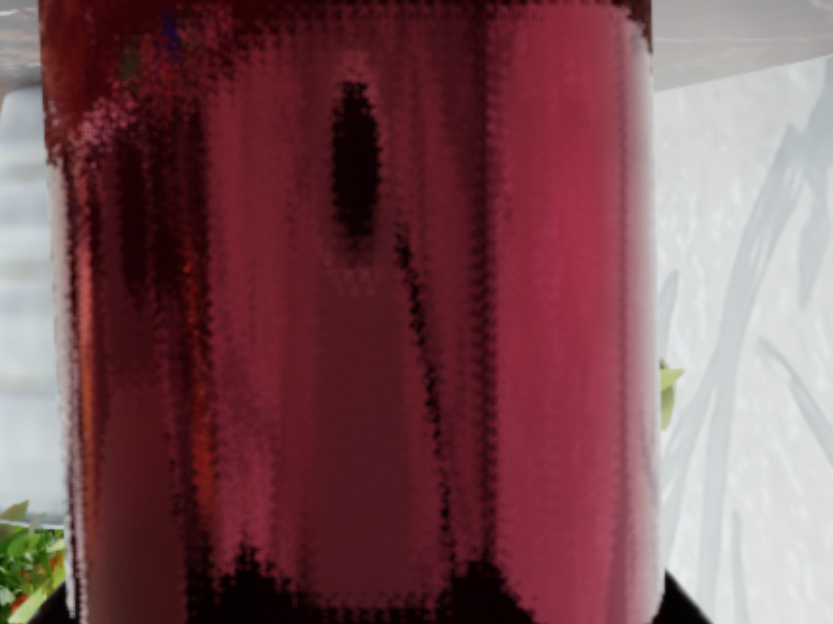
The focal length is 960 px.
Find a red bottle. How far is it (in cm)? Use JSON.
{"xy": [263, 205], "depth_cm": 6.1}
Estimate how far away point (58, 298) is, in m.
0.07
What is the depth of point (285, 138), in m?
0.06
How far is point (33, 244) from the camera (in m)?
0.26
